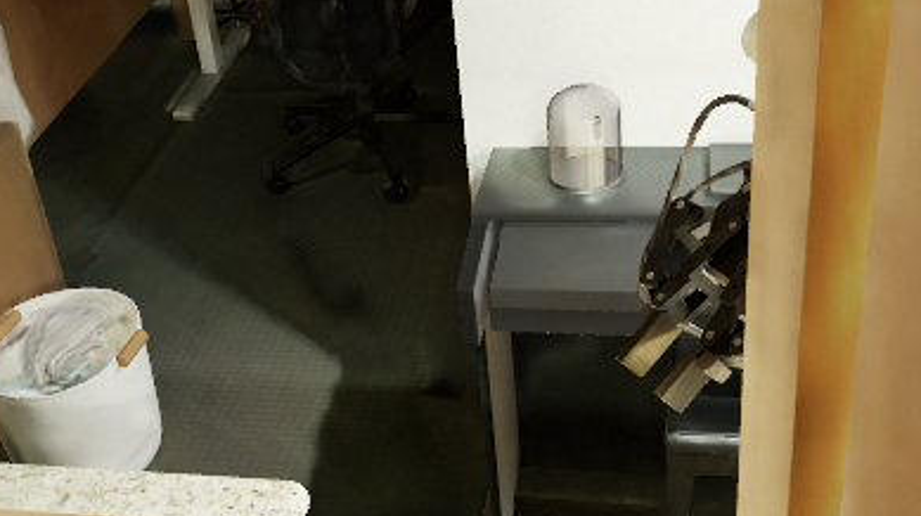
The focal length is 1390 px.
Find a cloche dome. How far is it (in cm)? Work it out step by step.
Pixel: (595, 131)
Opposite edges: (584, 83), (584, 188)
Size in pixels = 188 - 83 = 105 px
Real size ~ 18.0 cm
Distance = focal length * real size / size in pixels = 1390 * 18.0 / 105 = 238.3 cm
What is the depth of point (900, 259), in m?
0.237
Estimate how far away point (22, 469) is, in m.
1.746
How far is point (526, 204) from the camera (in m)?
2.438
